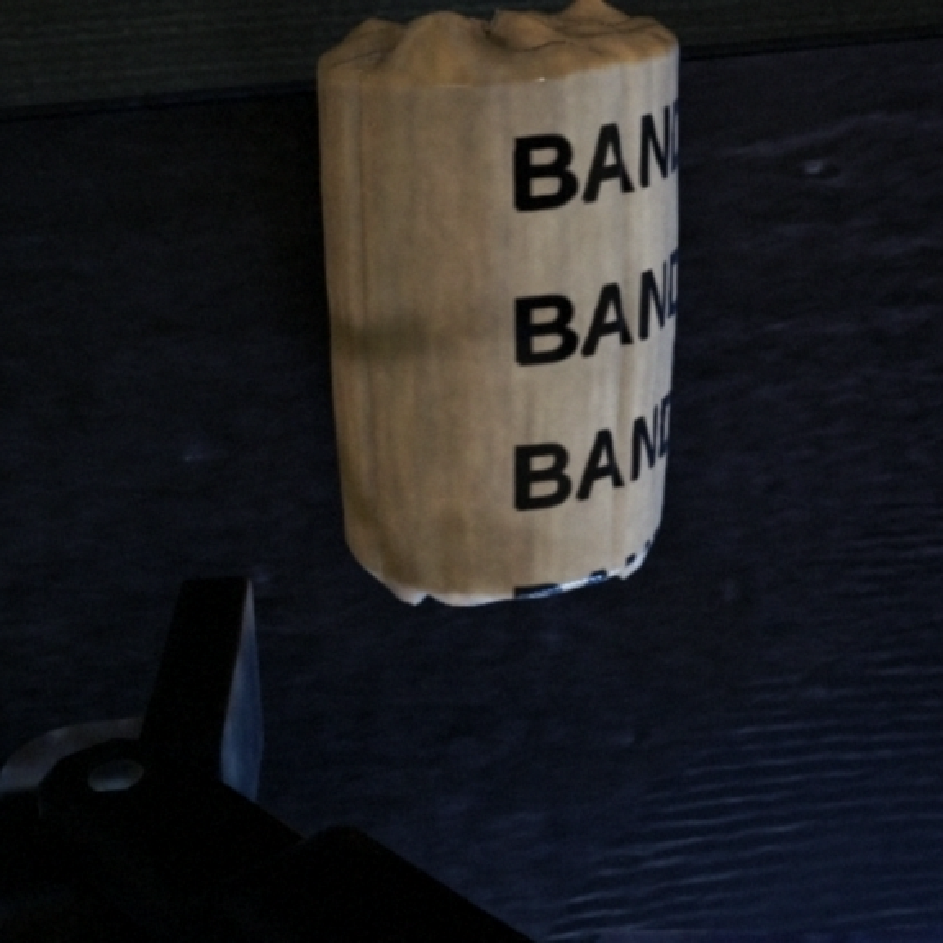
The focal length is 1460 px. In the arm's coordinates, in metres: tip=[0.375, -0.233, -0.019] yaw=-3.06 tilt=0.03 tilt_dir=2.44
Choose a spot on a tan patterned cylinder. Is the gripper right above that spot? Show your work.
Tan patterned cylinder: pixel (536, 379)
Where the gripper would land: (588, 487)
Error right in the picture ≈ -0.009 m
Error up in the picture ≈ 0.017 m
Picture right, in the arm's axes = (cos(yaw), sin(yaw)) = (cos(-3.06), sin(-3.06)) = (-0.997, -0.082)
Picture up, in the arm's axes = (-sin(yaw), cos(yaw)) = (0.082, -0.997)
Move = error right × picture right + error up × picture up = -0.009 × (-0.997, -0.082) + 0.017 × (0.082, -0.997) = (0.010, -0.016) m
Target = tip + move = (0.375, -0.233) + (0.010, -0.016) = (0.385, -0.249) m
Distance to move = √(0.010² + (-0.016)²) = 0.019 m
Lined up (within 0.02 m)? 0.019 < 0.02, so yes
